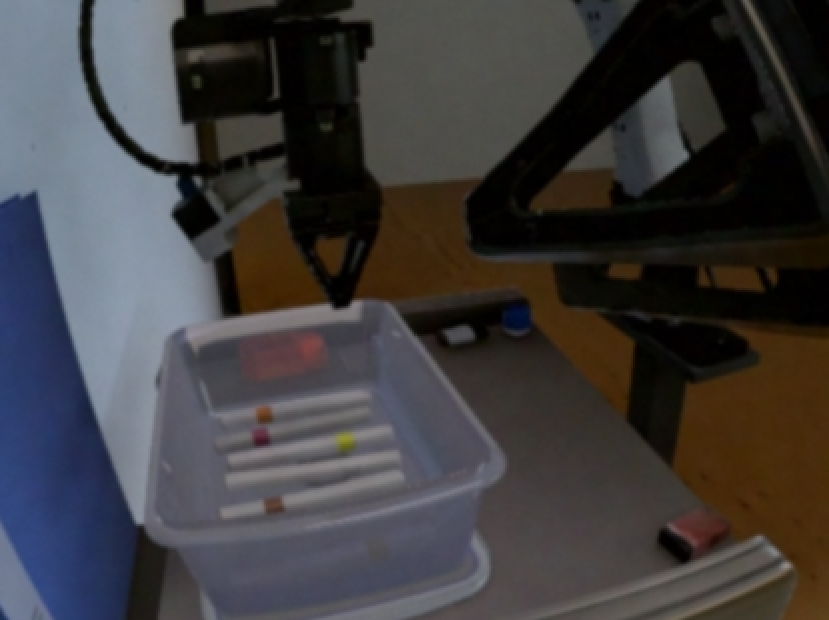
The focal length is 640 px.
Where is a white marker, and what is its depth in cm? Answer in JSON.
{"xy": [311, 411], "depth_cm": 49.9}
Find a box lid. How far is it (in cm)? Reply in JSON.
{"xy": [365, 617], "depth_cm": 30.6}
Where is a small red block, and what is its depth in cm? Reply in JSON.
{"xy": [689, 541], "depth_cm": 33.8}
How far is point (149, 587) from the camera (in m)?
0.435
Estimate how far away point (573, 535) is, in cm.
37.5
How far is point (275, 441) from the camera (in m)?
0.463
